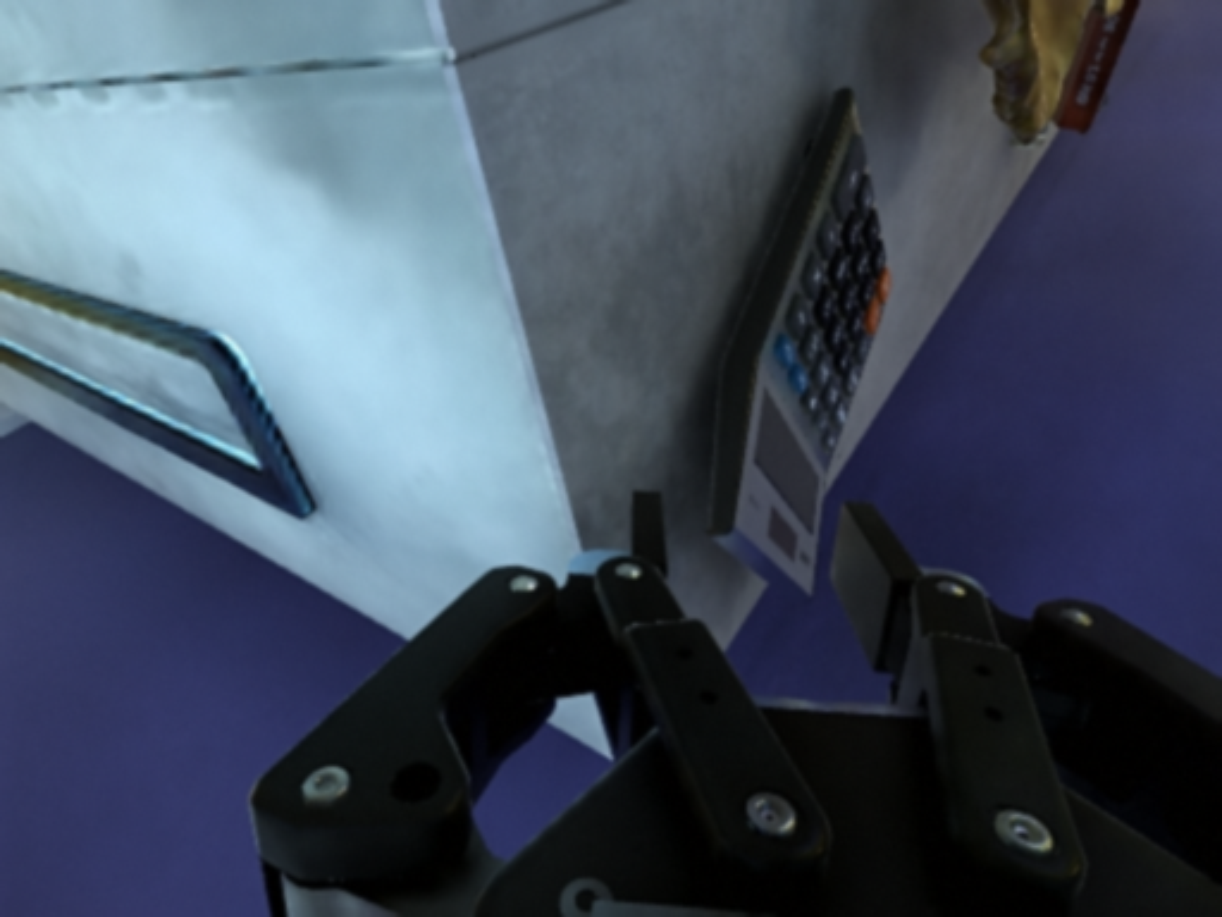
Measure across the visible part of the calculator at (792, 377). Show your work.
Actual span ≈ 14.0 cm
Endpoints: (745, 565), (857, 119)
Span in pixels = √((857 − 745)² + (565 − 119)²) = 460 px
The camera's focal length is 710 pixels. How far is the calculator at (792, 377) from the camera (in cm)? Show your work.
Depth = focal length × actual span / span in pixels = 710 × 14.0 / 460 = 21.6 cm
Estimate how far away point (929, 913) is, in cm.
7.0
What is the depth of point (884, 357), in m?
0.362
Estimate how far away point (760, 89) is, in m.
0.187
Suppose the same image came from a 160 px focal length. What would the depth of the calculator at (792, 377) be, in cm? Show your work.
Depth = focal length × actual span / span in pixels = 160 × 14.0 / 460 = 4.9 cm
